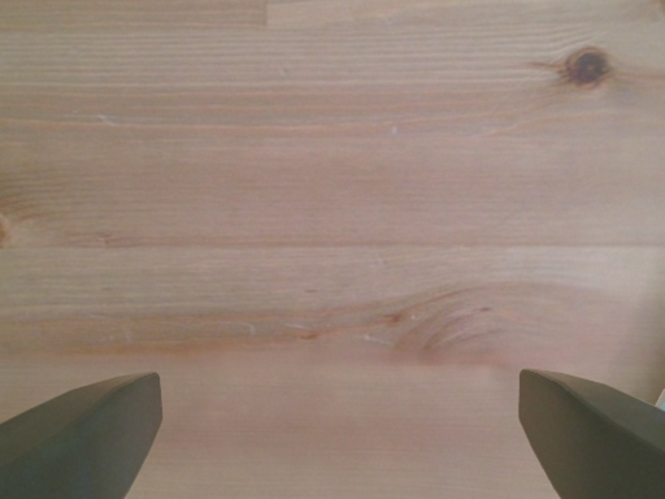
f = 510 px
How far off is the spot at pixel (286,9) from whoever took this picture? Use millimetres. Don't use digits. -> Two hundred seventeen millimetres.
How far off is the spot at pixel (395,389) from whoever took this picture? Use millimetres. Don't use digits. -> Two hundred eighteen millimetres.
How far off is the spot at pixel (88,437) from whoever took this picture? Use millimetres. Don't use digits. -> Eighty-five millimetres.
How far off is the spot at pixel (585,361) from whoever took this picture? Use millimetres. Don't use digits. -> Two hundred fifteen millimetres.
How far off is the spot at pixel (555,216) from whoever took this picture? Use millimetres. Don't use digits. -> Two hundred fourteen millimetres.
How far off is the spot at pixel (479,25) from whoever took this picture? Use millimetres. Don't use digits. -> Two hundred fourteen millimetres.
